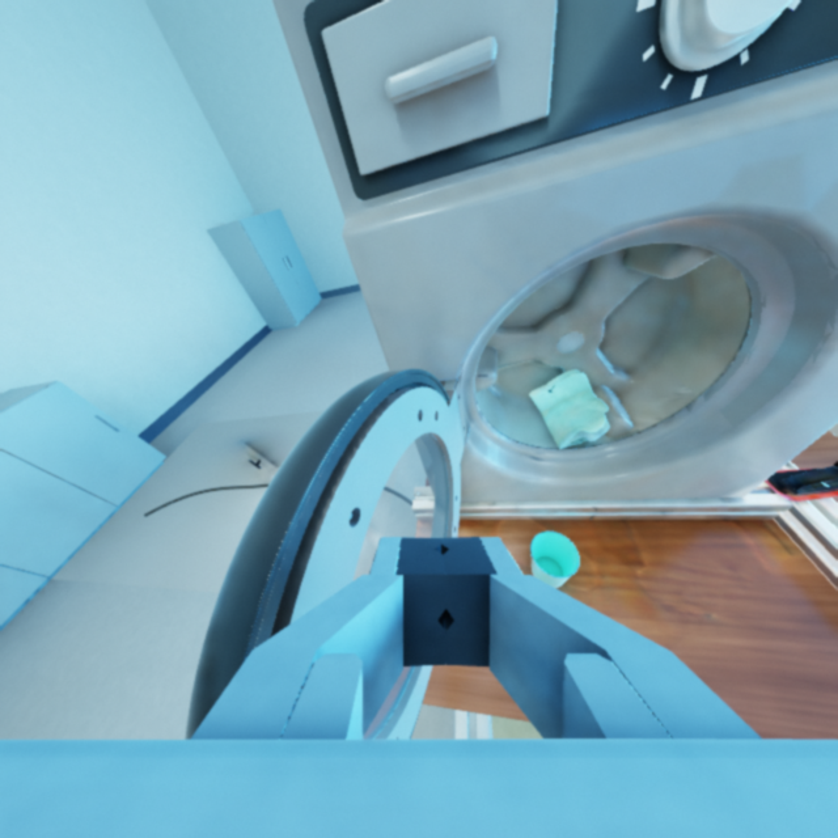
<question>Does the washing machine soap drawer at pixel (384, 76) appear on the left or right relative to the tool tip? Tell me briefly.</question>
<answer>Going by the photo, left.</answer>
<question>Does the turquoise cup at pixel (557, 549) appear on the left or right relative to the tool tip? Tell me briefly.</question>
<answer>Going by the photo, right.</answer>
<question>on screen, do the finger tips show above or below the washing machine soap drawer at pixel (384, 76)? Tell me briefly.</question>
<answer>The finger tips appear below the washing machine soap drawer at pixel (384, 76) in the photo.</answer>
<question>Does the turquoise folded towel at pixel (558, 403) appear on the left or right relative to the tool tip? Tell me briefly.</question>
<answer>Going by the photo, right.</answer>
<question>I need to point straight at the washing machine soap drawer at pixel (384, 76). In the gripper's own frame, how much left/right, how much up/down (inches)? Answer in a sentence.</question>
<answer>Shift 0.9 in to the left and 7.9 in up.</answer>
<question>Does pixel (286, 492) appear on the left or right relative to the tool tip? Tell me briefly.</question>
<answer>Going by the photo, left.</answer>
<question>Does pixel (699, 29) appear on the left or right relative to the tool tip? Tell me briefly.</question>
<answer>Going by the photo, right.</answer>
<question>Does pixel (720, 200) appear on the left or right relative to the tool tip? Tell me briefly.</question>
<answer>Going by the photo, right.</answer>
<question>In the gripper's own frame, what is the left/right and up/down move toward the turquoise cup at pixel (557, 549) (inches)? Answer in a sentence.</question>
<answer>To line the gripper up with the turquoise cup at pixel (557, 549) in its own frame, it should move 6.6 in to the right and 5.3 in down.</answer>
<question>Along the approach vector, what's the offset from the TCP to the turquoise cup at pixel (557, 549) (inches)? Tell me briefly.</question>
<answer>9.9 in along the approach axis.</answer>
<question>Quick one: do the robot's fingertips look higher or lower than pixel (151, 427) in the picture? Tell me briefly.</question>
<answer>In the picture, the robot's fingertips appear lower than pixel (151, 427).</answer>
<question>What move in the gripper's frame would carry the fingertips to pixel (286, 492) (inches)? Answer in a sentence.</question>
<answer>The TCP reaches pixel (286, 492) after a tool-frame translation of 1.8 in to the left, 0.6 in up and 0.5 in forward.</answer>
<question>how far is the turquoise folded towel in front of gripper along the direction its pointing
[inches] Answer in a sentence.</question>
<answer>That'd be 11.8 in.</answer>
